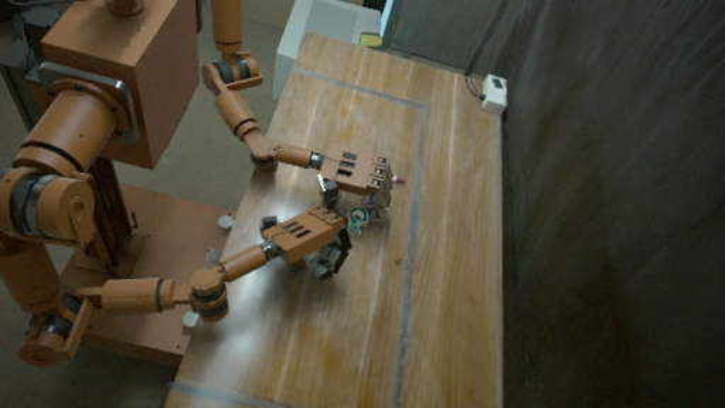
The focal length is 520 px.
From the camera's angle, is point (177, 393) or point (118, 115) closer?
point (118, 115)

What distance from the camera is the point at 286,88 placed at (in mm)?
1646

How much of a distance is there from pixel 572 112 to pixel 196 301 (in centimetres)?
100.1

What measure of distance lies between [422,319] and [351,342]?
0.193 metres

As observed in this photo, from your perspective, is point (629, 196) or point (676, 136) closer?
point (676, 136)

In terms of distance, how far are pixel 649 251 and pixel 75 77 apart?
3.369ft

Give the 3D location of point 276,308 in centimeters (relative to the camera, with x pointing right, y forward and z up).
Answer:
(-20.4, 122.8, -24.8)

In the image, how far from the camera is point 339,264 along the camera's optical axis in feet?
3.951

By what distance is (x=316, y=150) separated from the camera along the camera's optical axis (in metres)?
1.527

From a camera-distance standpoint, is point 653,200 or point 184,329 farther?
point 184,329

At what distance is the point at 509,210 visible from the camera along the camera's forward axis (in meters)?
1.617

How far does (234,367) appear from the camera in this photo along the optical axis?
3.709 ft

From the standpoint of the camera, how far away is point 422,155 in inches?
63.28

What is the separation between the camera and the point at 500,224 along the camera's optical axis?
59.69 inches

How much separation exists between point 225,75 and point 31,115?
48.0cm

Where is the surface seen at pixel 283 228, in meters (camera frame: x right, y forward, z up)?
(-0.181, 1.189, -0.057)

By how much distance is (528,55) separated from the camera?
1.708 meters

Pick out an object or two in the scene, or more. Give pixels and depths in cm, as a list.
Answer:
- white box (497, 84): 180.8 cm
- green tape (351, 224): 136.8 cm
